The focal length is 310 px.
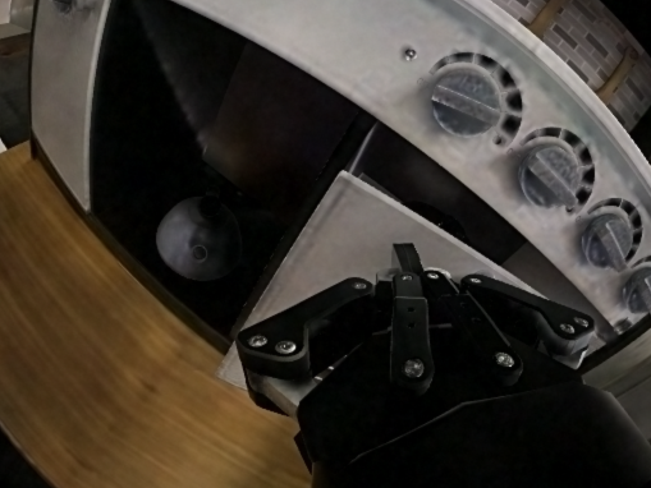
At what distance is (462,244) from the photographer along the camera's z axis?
0.163 metres

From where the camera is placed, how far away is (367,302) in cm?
11.6

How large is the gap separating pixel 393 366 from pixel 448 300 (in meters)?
0.036

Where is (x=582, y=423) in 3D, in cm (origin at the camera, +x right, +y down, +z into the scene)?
(3.4, 2.6, 2.7)

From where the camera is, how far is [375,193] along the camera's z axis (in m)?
0.151

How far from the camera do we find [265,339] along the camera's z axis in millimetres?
88

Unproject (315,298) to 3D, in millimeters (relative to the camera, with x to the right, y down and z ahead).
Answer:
(-4, 19, 110)

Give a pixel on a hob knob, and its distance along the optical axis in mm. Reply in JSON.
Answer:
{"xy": [468, 116], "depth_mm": 151}

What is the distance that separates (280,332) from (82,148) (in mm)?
408

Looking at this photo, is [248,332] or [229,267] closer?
[248,332]

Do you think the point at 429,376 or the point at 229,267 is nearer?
the point at 429,376

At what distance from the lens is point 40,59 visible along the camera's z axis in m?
0.285

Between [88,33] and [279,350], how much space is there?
383 millimetres

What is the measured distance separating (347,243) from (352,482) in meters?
0.139

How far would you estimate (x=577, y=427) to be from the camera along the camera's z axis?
27 mm

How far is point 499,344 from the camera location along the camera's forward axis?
0.242 ft

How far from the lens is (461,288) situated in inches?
4.57

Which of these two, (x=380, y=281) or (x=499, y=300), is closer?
(x=499, y=300)
